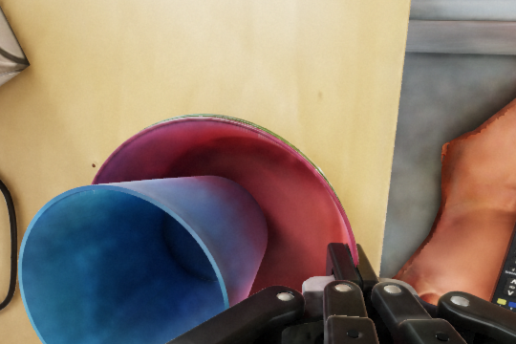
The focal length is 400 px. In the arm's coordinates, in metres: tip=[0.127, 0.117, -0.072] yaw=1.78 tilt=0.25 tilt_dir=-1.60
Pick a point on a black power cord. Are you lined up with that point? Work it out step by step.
Black power cord: pixel (13, 222)
Where the gripper would land: (343, 255)
Gap right in the picture ≈ -0.244 m
Gap up in the picture ≈ -0.026 m (as if seen from straight overhead; perspective puts the point's pixel above the landing spot)
Picture right, in the arm's axes = (cos(yaw), sin(yaw)) = (cos(1.78), sin(1.78)) = (-0.208, 0.978)
Picture up, in the arm's axes = (-sin(yaw), cos(yaw)) = (-0.978, -0.208)
Move = gap right × picture right + gap up × picture up = -0.244 × (-0.208, 0.978) + (-0.026) × (-0.978, -0.208) = (0.076, -0.233) m
Target = tip + move = (0.127, 0.117) + (0.076, -0.233) = (0.203, -0.116) m
Distance to move = √(0.076² + (-0.233)²) = 0.245 m
Lined up (within 0.02 m)? 0.245 ≥ 0.02, so no
